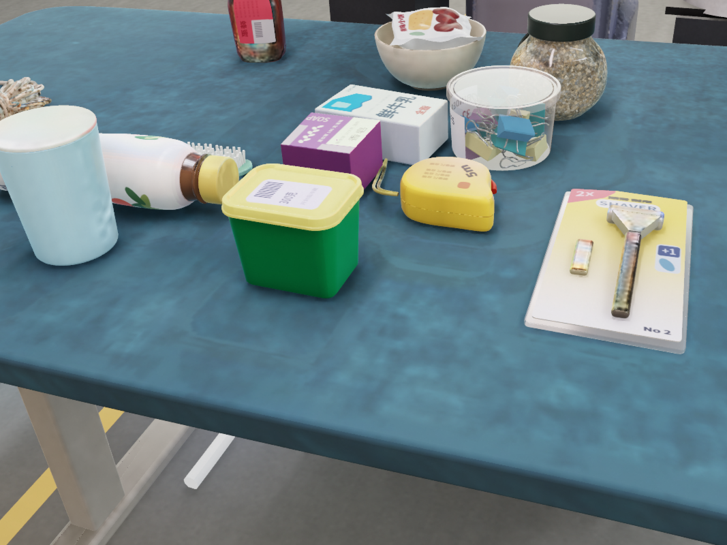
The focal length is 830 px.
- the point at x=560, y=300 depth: 55.7cm
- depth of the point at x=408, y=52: 84.0cm
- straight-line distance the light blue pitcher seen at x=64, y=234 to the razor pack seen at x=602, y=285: 39.2cm
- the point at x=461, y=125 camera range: 72.6cm
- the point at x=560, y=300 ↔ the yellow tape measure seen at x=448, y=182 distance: 14.6cm
